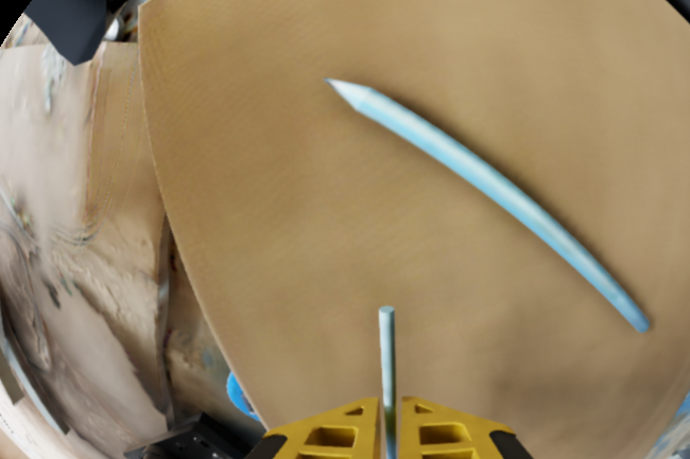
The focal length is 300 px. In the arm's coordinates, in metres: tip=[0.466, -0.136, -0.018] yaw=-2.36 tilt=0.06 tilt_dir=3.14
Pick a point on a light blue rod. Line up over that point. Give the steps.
Light blue rod: pixel (448, 148)
Going straight down, the gripper lands at: (389, 367)
Gap right in the picture ≈ 0.017 m
Gap up in the picture ≈ 0.074 m
Picture right, in the arm's axes = (cos(yaw), sin(yaw)) = (cos(-2.36), sin(-2.36)) = (-0.710, -0.704)
Picture up, in the arm's axes = (-sin(yaw), cos(yaw)) = (0.704, -0.710)
Move = gap right * picture right + gap up * picture up = 0.017 * (-0.710, -0.704) + 0.074 * (0.704, -0.710) = (0.040, -0.065) m
Target = tip + move = (0.466, -0.136) + (0.040, -0.065) = (0.506, -0.201) m
Distance to move = sqrt(0.040^2 + (-0.065)^2) = 0.076 m
Lined up already (within 0.02 m)? 0.076 >= 0.02, so no
